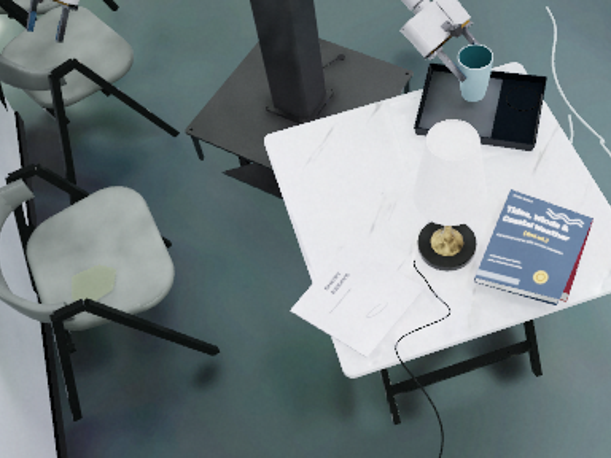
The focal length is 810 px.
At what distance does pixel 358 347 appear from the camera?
5.677 ft

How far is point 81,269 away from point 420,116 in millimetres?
1034

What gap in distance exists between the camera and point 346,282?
182.0 centimetres

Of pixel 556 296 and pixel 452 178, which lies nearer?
pixel 452 178

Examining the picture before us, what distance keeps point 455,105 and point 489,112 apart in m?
0.086

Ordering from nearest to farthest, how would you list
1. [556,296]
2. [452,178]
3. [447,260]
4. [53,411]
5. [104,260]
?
1. [452,178]
2. [556,296]
3. [447,260]
4. [104,260]
5. [53,411]

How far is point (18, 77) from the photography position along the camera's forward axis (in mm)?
2509

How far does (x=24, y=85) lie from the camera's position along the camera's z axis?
2.545 meters

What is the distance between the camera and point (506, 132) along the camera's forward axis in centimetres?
198.5

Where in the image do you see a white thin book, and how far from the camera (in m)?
(344,312), 1.780 m

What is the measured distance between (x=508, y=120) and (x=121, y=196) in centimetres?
114.6

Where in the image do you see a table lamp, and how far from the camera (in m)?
[454,143], 1.527 m

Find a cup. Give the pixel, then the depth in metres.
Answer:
(478, 61), 1.976 metres

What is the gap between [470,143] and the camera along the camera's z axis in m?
1.523

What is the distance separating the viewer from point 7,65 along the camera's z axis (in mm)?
2467

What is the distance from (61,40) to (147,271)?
0.656 meters

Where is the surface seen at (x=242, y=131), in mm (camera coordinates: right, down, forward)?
(-207, -323, 2692)

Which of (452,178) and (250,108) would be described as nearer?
(452,178)

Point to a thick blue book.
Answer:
[540,256]

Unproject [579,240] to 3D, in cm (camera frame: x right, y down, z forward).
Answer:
(58.9, 2.6, 171.6)

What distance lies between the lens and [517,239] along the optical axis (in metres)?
1.743
